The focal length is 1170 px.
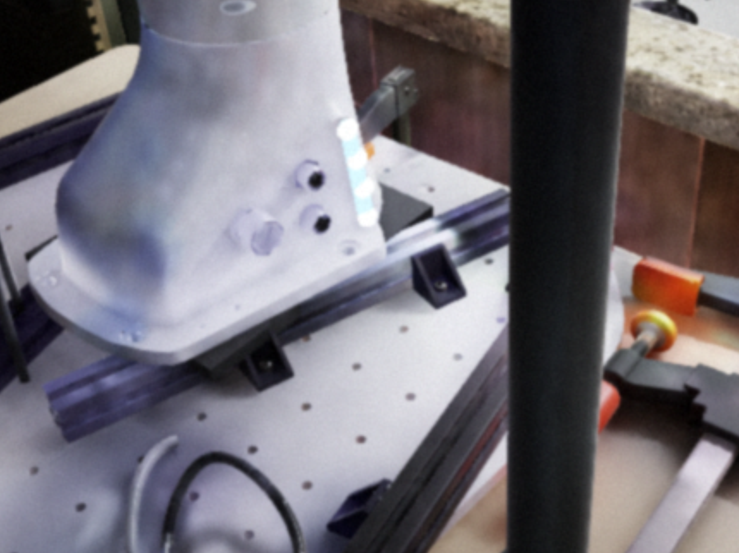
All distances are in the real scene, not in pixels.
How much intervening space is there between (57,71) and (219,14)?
0.86 metres

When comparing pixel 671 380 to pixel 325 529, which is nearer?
pixel 325 529

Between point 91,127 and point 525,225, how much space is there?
1.803ft

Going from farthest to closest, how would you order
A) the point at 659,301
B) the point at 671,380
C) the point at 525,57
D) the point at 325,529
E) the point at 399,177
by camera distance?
the point at 399,177 → the point at 659,301 → the point at 671,380 → the point at 325,529 → the point at 525,57

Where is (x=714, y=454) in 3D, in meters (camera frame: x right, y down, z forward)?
(0.172, 0.089, 0.579)

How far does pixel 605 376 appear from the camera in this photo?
0.62m

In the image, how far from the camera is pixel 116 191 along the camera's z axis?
636mm

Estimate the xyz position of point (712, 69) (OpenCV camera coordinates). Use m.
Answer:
(0.256, -0.155, 0.870)

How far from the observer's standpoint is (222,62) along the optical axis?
62.1 centimetres

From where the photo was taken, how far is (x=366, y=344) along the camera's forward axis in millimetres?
672

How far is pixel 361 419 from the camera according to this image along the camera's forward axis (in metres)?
0.62

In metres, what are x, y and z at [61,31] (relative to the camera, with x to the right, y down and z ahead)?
(-0.351, -0.279, 1.350)

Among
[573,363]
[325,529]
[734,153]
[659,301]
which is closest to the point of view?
[573,363]

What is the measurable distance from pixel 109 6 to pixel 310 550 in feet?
2.90

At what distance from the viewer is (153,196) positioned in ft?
2.05

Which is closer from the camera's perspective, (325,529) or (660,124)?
(325,529)

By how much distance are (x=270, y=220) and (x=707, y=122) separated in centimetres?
38.4

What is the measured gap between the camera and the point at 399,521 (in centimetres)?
54.5

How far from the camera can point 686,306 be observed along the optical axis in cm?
68.0

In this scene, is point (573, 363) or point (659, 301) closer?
point (573, 363)

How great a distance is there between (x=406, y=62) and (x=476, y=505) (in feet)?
1.99

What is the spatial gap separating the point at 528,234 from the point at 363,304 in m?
0.33

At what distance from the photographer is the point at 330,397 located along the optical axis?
640 millimetres
